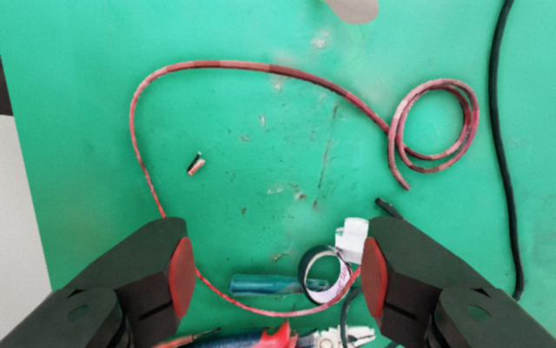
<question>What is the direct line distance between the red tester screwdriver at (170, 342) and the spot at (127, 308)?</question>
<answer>192 millimetres</answer>
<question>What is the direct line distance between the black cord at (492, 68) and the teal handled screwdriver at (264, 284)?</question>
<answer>263 millimetres</answer>
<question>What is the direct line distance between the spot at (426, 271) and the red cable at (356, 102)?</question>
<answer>120 millimetres</answer>
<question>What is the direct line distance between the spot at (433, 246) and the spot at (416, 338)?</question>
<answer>41 millimetres</answer>
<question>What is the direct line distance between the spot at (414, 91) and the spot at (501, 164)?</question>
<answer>127 millimetres</answer>
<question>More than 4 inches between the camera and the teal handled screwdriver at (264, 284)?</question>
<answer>yes</answer>
